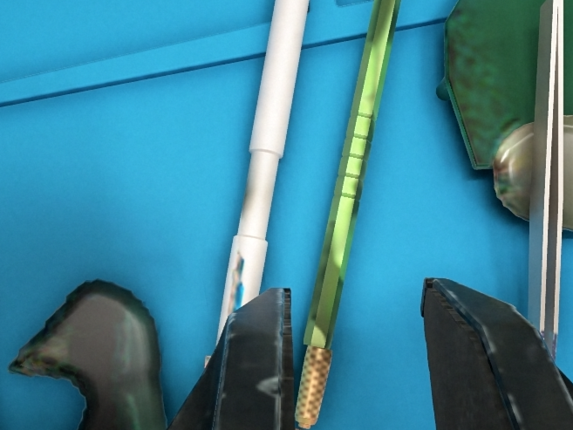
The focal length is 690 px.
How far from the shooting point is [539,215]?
0.155 metres

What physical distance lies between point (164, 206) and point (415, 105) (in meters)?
0.068

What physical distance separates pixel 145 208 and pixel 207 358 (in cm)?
4.0

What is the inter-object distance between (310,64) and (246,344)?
0.116 m

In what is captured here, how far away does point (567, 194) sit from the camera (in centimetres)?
16.1

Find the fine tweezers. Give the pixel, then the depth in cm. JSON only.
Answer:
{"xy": [542, 315], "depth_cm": 15.5}

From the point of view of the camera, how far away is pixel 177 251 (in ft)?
0.551

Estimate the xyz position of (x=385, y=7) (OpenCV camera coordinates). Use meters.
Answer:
(0.025, -0.052, 0.174)

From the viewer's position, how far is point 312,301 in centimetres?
16.4

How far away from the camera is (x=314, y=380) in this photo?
157 millimetres

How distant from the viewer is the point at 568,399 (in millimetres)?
66

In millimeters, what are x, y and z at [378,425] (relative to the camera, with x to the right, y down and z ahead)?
(22, 51, 163)

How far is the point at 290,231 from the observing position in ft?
0.558

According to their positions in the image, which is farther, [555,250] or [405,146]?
[405,146]

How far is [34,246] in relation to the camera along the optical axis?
6.58 inches

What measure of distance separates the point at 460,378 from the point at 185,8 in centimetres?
13.2
